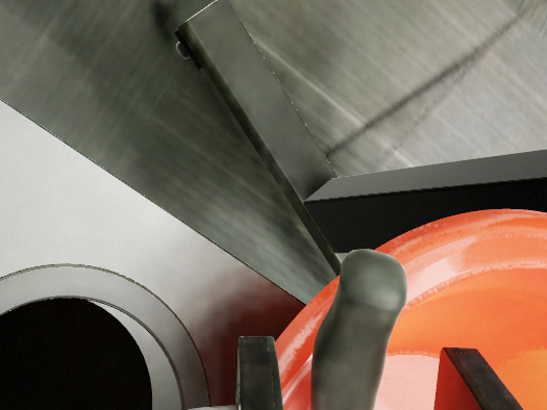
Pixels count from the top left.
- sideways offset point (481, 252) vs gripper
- 3.7cm right
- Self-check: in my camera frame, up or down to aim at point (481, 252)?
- Up
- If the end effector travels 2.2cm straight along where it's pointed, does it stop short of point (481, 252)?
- Yes
